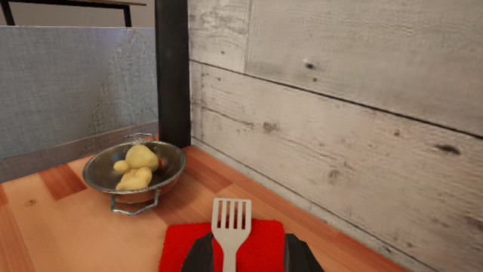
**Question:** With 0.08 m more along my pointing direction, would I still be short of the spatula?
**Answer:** no

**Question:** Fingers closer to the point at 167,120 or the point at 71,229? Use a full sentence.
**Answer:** If you compare the point at 71,229 and the point at 167,120, the one nearest the gripper jaws is the point at 71,229.

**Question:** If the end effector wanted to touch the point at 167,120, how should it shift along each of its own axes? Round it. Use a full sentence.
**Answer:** The fingertips will meet the point at 167,120 after a gripper-frame move of 0.10 m left, 0.03 m up and 0.19 m forward.

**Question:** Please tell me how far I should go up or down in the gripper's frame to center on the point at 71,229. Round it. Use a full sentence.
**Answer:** In the gripper's frame, the vertical correction needed to align with the point at 71,229 is 0.03 m down.

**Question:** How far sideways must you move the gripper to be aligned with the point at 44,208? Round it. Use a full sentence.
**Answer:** Lining my fingers up with the point at 44,208 takes a sideways move of 0.18 m left.

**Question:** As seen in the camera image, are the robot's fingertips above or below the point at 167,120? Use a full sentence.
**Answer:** The robot's fingertips appear below the point at 167,120 in the camera image.

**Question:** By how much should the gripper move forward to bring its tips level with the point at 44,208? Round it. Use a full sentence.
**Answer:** Measured along the approach axis, the fingertips are short of the point at 44,208 by 0.08 m.

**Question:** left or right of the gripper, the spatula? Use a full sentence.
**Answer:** To center on the spatula, the arm must translate left.

